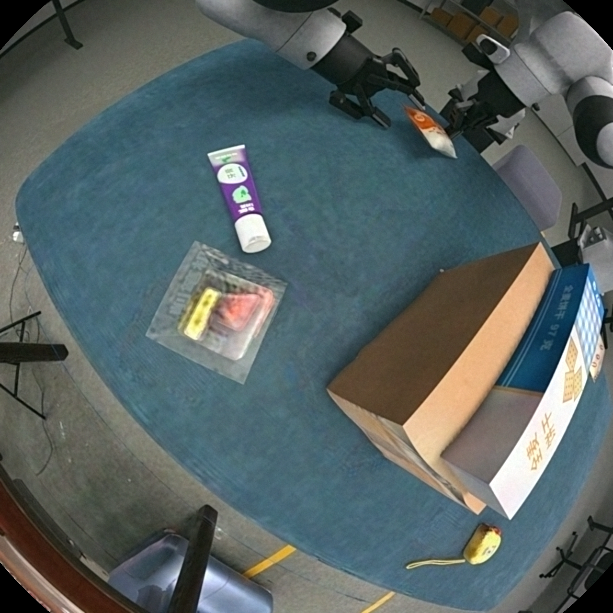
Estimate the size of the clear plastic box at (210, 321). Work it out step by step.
Real size ≈ 8.4 cm
Edge pixels: (193, 361), (239, 260)
Size in the image = √((239 - 193)² + (361 - 260)²) = 111 px
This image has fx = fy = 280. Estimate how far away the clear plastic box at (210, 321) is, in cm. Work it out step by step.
Depth = focal length · real size / size in the image = 280 · 8.4 / 111 = 21.2 cm
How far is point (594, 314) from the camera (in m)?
0.14
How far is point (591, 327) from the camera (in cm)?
13.7
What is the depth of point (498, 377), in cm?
15.9
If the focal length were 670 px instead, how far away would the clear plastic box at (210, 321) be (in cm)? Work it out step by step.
Depth = focal length · real size / size in the image = 670 · 8.4 / 111 = 50.7 cm
